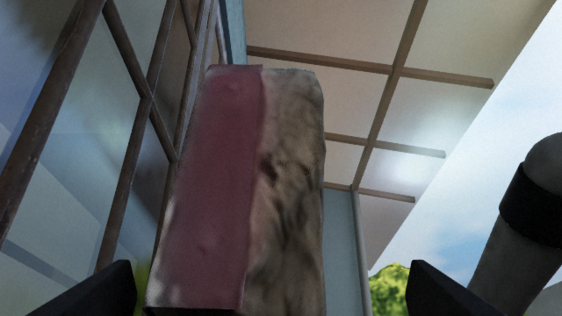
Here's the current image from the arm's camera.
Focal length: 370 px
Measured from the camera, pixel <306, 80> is 5.5 inches away.
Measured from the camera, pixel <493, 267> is 17.6 inches away.
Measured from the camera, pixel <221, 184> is 4.1 inches away.
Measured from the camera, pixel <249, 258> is 3.6 inches away.
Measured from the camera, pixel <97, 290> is 3.3 inches away.
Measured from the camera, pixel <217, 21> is 58.6 inches away.
